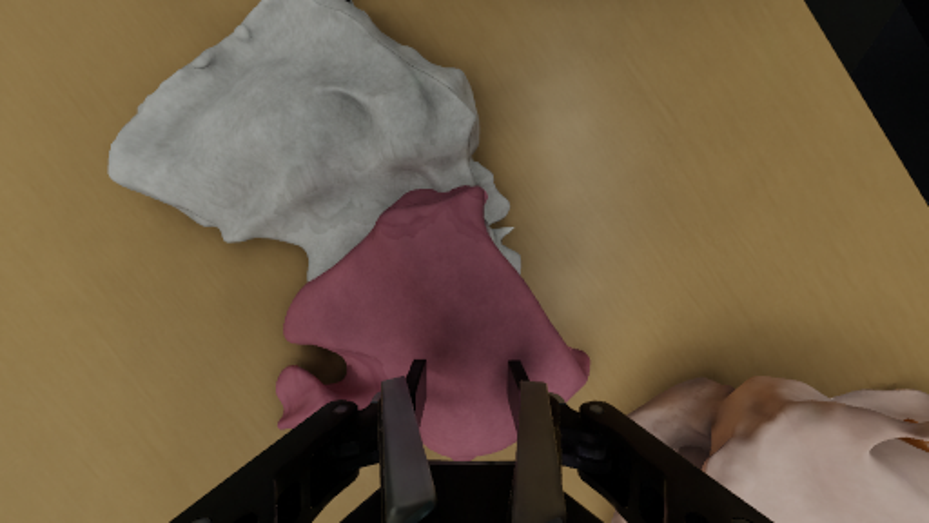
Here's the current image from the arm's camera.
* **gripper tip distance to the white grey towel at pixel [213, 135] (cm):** 20.2
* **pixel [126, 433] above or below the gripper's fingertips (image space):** below
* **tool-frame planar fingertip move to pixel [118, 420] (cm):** left: 26.5, down: 6.4
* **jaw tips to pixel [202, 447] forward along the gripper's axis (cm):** 5.8
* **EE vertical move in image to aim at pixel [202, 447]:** down
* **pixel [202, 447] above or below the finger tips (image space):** below
